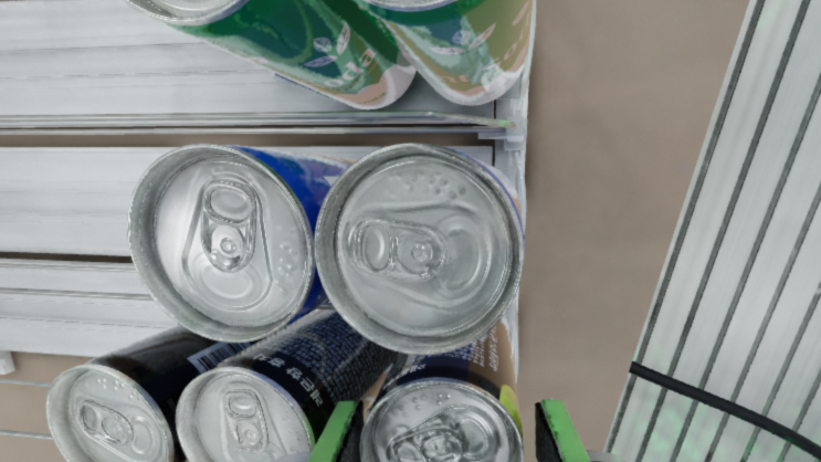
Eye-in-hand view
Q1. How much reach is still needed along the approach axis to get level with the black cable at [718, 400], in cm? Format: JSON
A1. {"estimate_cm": 16.4}

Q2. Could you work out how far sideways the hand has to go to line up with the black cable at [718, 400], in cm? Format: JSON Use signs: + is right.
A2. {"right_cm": 21.2}

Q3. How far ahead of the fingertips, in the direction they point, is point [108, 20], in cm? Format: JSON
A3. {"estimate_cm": 12.2}

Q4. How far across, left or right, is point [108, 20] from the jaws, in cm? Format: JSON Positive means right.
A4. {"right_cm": -18.6}

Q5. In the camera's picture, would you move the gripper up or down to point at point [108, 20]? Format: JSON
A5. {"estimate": "up"}

